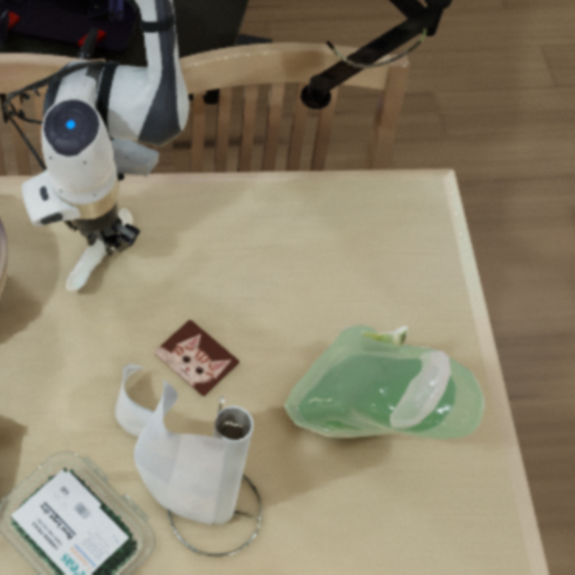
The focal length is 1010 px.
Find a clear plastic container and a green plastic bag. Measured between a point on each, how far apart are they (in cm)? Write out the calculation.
Clear plastic container: at (53, 513), depth ~ 130.5 cm
Green plastic bag: at (339, 397), depth ~ 134.1 cm
Difference across the image ~ 40.2 cm
Depth difference = 134.1 - 130.5 = 3.6 cm
Straight-line distance = sqrt(difference across the image**2 + depth difference**2) = sqrt(40.2**2 + 3.6**2) = 40.4 cm
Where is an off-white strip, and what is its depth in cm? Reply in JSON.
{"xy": [72, 282], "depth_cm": 150.8}
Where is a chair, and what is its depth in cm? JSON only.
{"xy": [269, 58], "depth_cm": 166.6}
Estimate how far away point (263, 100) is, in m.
2.75
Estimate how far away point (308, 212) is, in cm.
162.4
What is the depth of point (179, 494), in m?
1.29
